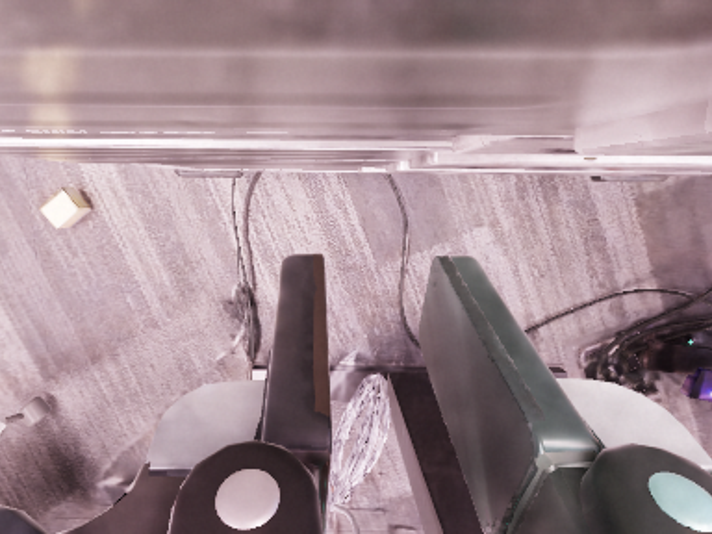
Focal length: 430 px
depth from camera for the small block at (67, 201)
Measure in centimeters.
Somewhere near 74.5cm.
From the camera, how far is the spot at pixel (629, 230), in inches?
Its depth is about 35.0in.
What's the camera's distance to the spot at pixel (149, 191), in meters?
Maybe 0.794m.
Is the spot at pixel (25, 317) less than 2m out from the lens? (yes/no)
yes
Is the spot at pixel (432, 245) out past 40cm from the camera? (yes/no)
yes
